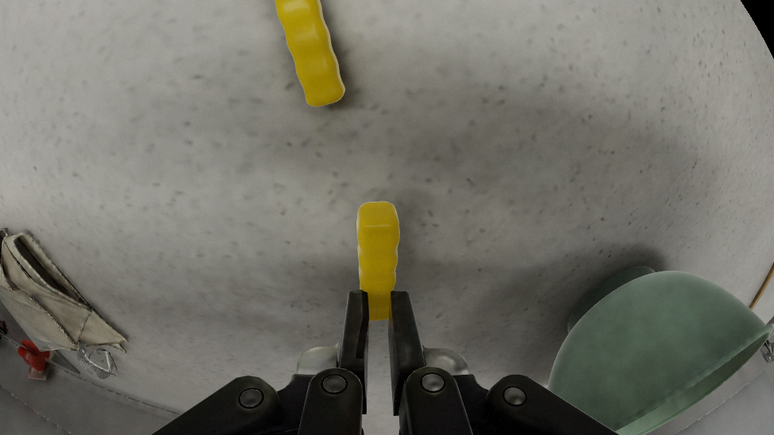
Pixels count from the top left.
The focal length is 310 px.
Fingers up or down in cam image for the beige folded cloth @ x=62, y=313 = Down
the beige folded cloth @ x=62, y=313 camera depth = 177 millimeters
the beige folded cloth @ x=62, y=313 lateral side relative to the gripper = Left
